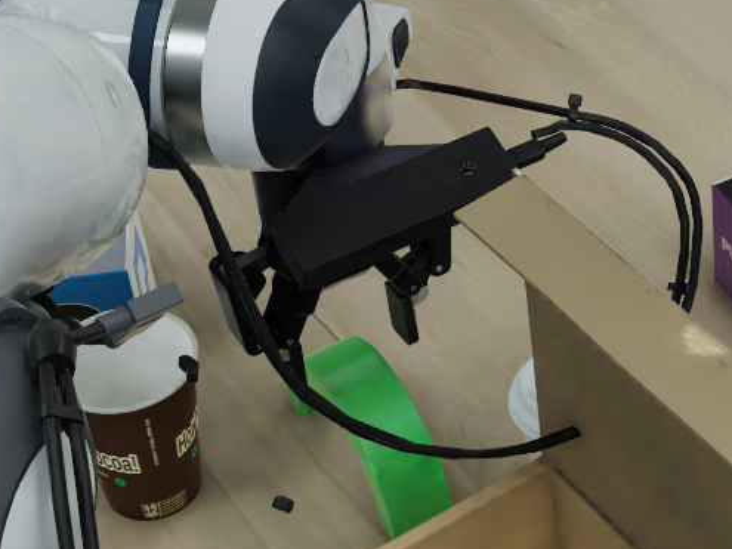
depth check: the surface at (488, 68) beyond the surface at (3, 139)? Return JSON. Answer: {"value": true}
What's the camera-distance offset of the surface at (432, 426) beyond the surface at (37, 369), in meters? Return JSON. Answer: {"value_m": 0.680}
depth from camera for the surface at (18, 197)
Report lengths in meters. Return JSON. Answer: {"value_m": 0.793}
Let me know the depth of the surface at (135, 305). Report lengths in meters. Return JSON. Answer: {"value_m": 0.777}
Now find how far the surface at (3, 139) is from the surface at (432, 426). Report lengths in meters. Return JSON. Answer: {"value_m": 0.658}
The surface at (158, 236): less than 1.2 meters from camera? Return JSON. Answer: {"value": false}
